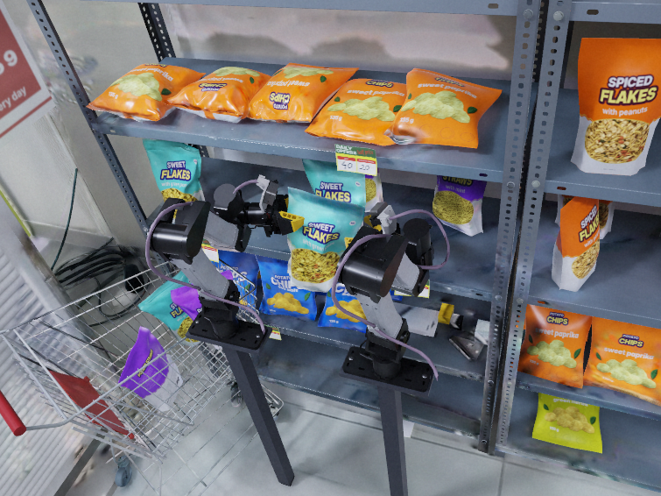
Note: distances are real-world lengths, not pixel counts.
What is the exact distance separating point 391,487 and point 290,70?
1236 millimetres

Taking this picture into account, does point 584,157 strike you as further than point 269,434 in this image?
No

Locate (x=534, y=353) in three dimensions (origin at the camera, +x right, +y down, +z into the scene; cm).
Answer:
(59.5, 30.7, 166.8)

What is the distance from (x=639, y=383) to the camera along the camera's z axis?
1.558 metres

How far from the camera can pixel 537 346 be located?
165.6 cm

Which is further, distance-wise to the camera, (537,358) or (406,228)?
(537,358)

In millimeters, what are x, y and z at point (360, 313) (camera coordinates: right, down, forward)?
(96, 210, 1856)

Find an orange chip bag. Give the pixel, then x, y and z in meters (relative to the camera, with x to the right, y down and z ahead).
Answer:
(220,89), at (-0.275, -0.394, 1.429)

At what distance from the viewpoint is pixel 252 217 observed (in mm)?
1414

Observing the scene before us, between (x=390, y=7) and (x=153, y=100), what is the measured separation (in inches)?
28.05

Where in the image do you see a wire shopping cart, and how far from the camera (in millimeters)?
(97, 411), 1636 millimeters

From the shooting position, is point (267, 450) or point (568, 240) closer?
point (568, 240)

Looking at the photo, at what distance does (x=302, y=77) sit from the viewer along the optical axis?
1423 millimetres

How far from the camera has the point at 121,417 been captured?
1824 millimetres

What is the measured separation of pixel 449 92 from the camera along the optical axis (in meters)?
1.287

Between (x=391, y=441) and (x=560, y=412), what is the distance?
2.516ft

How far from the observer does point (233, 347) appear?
4.703ft

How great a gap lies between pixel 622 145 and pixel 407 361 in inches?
25.35

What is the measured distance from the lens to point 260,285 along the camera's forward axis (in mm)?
2104
